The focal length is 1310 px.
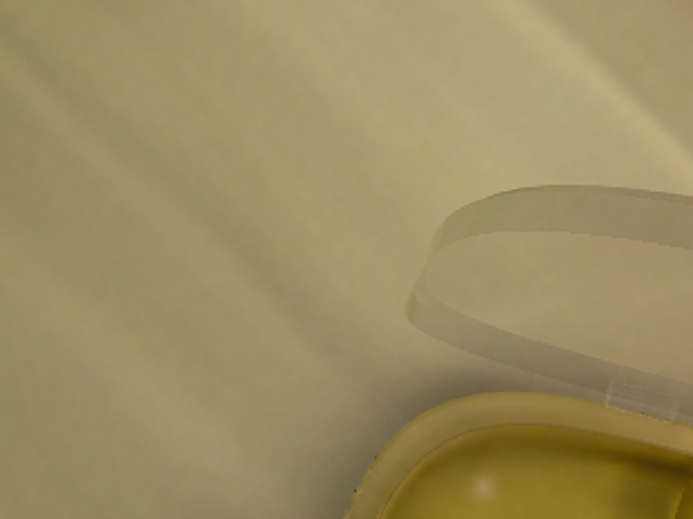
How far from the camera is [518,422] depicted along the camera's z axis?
0.134 metres

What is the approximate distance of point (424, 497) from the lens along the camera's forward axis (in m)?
0.144

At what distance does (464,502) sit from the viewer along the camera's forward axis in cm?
14.5

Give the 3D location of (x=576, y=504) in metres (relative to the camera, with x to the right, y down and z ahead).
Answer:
(0.026, 0.027, 0.146)

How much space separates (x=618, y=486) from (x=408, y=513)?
0.078 feet

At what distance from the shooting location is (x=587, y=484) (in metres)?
0.146

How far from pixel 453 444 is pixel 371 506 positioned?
12 mm

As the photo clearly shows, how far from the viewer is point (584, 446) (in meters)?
0.142

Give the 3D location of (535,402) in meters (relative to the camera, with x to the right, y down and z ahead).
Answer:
(0.019, 0.015, 0.134)

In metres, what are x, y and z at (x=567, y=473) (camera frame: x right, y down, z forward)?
(0.025, 0.024, 0.145)

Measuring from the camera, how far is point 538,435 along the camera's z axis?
0.141 metres

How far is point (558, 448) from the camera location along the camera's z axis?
0.471 ft

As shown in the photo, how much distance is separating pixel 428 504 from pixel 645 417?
0.026m

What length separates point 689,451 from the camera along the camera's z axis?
134mm

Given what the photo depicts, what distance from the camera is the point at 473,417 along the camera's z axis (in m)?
0.134
